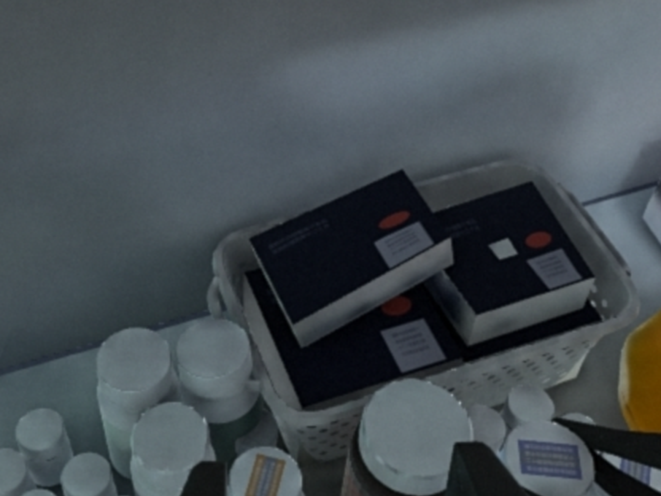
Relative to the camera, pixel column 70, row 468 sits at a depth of 21.9 inches.
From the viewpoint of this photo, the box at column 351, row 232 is 23.2 inches away.
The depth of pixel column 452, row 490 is 4.0 inches.
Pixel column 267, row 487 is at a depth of 20.3 inches.
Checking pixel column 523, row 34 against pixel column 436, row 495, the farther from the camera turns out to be pixel column 523, row 34.
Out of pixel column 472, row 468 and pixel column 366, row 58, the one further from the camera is pixel column 366, row 58.
